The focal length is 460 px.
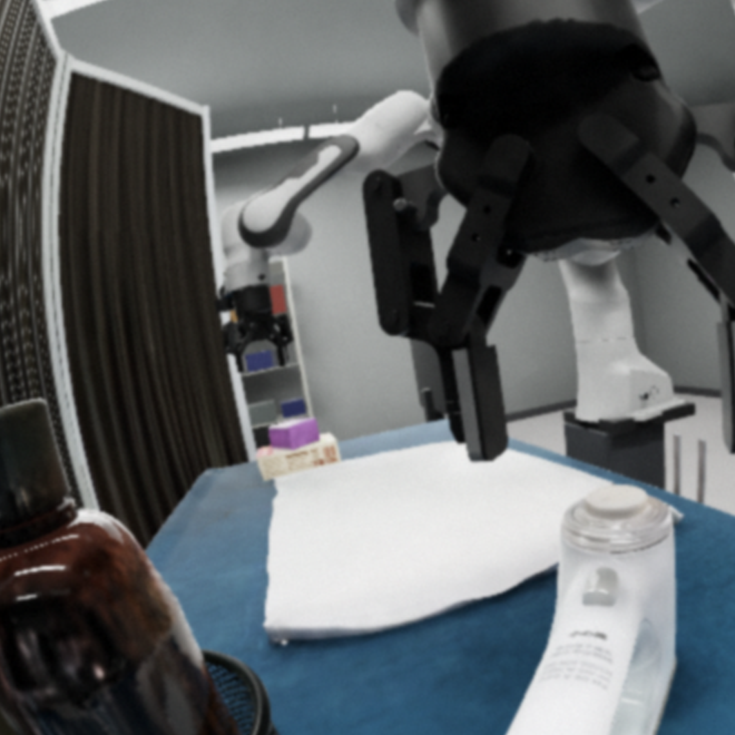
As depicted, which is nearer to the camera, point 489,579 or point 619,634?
point 619,634

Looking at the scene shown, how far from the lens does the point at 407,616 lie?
28.0cm

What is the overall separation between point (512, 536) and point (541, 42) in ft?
1.20

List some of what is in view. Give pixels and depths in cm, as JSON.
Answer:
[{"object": "dark brown bottle", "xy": [156, 725], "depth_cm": 7.6}, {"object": "white handheld steamer", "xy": [616, 650], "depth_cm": 10.6}, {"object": "white cloth", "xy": [362, 536], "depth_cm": 43.4}]

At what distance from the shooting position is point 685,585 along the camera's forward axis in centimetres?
23.4

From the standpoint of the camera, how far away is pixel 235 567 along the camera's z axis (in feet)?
1.43

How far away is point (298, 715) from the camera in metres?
0.20

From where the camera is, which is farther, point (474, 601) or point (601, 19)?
point (474, 601)

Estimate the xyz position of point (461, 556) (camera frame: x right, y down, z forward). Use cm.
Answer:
(7.6, 15.3, 34.2)

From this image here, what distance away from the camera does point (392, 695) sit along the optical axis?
20.9 cm

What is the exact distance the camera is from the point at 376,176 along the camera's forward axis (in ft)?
0.49

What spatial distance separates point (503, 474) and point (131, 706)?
537 millimetres

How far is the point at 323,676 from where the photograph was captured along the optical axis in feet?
0.78

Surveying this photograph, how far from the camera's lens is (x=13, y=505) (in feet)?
0.26

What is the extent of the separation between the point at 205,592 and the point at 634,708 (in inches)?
15.04

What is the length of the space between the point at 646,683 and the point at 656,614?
3.1cm

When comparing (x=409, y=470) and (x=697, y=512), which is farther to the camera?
(x=409, y=470)

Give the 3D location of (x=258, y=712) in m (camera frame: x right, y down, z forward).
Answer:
(-0.036, 0.097, 0.103)
